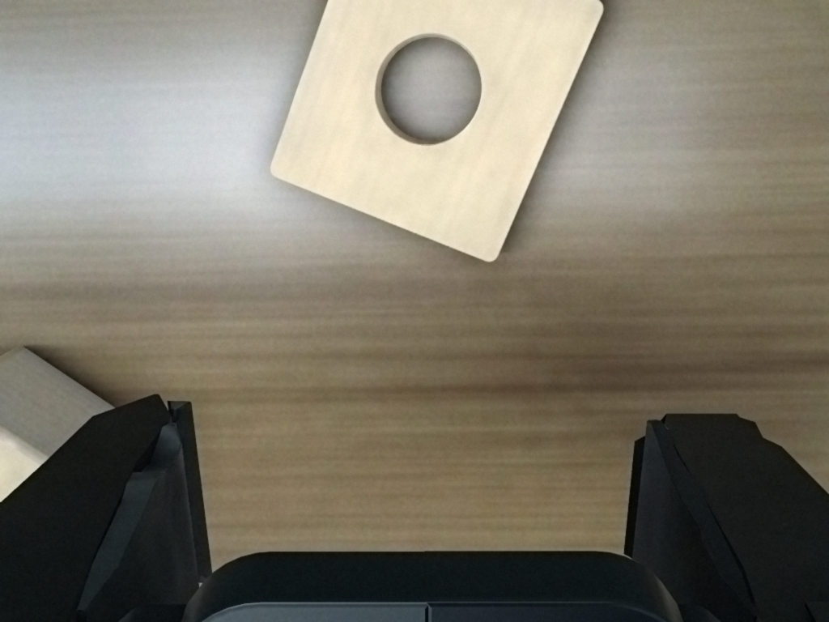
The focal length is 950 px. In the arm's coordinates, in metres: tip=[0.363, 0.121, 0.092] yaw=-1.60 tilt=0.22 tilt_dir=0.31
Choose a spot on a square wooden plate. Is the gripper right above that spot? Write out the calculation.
Square wooden plate: at (512, 42)
Spot straight below the gripper: (443, 343)
Error right in the picture ≈ 0.011 m
Error up in the picture ≈ 0.054 m
Picture right, in the arm's axes = (cos(yaw), sin(yaw)) = (cos(-1.60), sin(-1.60)) = (-0.029, -1.000)
Picture up, in the arm's axes = (-sin(yaw), cos(yaw)) = (1.000, -0.029)
Move = error right × picture right + error up × picture up = 0.011 × (-0.029, -1.000) + 0.054 × (1.000, -0.029) = (0.054, -0.013) m
Target = tip + move = (0.363, 0.121) + (0.054, -0.013) = (0.417, 0.108) m
Distance to move = √(0.054² + (-0.013)²) = 0.056 m
Lined up (within 0.02 m)? 0.056 ≥ 0.02, so no
